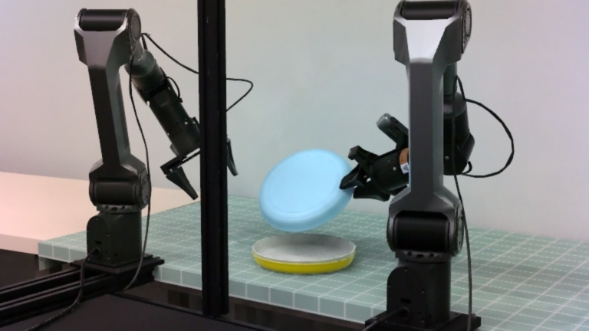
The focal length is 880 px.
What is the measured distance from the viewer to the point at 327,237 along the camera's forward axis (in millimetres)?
1647

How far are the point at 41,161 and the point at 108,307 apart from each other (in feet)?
4.451

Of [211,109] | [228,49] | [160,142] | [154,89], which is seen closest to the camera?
[211,109]

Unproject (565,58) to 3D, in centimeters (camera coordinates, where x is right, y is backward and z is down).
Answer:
(52.8, -171.9, -20.8)

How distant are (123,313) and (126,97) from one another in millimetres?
1144

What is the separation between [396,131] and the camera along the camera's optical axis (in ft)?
4.864

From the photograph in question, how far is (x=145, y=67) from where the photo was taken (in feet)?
5.288

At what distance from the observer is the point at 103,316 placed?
4.444ft

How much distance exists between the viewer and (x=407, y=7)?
118.6 cm

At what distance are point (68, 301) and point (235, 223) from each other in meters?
0.550

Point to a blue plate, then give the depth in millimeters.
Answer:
[306, 175], 1577 millimeters

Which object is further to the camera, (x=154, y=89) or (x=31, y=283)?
(x=154, y=89)

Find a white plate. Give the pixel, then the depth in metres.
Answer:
(310, 250), 1.609 metres

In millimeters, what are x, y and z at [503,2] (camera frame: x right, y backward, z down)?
(421, -1776, -328)

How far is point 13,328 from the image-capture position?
1302 millimetres

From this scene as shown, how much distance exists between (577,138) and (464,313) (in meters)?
0.595

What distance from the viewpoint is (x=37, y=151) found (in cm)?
265.7

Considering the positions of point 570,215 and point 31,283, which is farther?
point 570,215

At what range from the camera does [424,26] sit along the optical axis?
1156 millimetres

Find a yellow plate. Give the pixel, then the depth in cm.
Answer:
(278, 265), 149.7 cm
